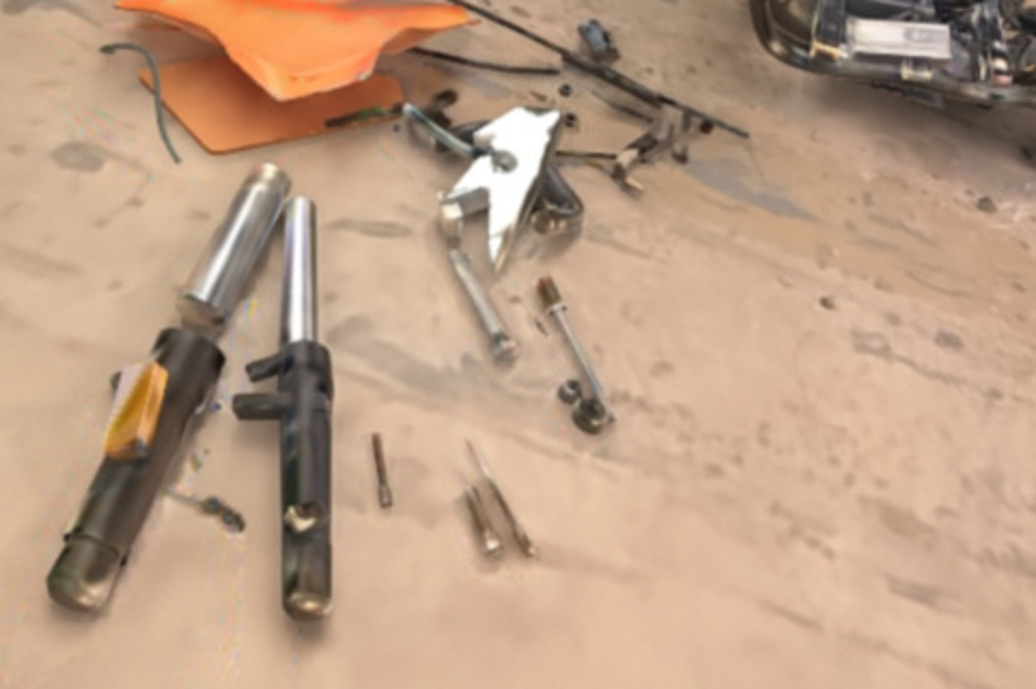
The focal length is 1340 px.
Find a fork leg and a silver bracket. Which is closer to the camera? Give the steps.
Fork leg: at (117, 496), depth ≈ 87.0 cm
Silver bracket: at (518, 134), depth ≈ 119.0 cm
Compare the depths: 87.0 < 119.0
Closer: fork leg
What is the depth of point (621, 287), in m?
1.160
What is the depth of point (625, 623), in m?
0.956
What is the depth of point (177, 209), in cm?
107.7
